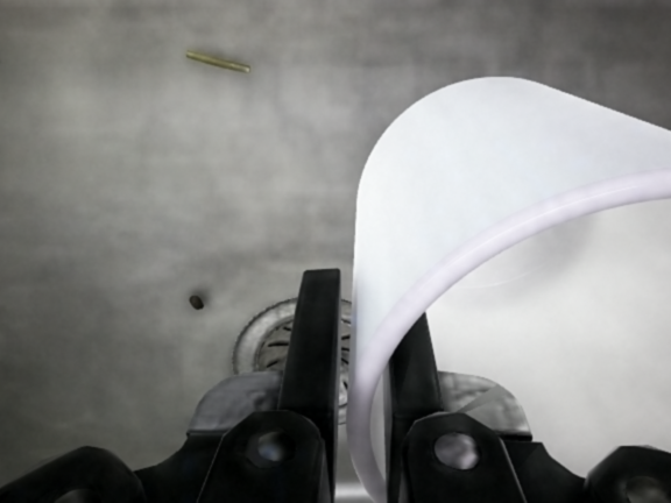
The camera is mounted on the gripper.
The spot at (285, 97) is at a depth of 22.9 cm.
The image puts the spot at (577, 126) at a depth of 6.8 cm.
Straight-line distance, the spot at (543, 21) to the spot at (577, 126): 17.5 cm.
Between the spot at (521, 108) and the spot at (378, 58), the one that lies farther from the camera is the spot at (378, 58).
Along the camera's viewing axis, the spot at (572, 261) is 14.0 cm out.
The spot at (530, 120) lies at a distance from the spot at (521, 108) of about 0.9 cm.
When the spot at (530, 120) and the spot at (543, 21) are compared by distance to the camera, the closer is the spot at (530, 120).
The estimated distance from the spot at (285, 97) to the spot at (572, 261) is 15.3 cm.
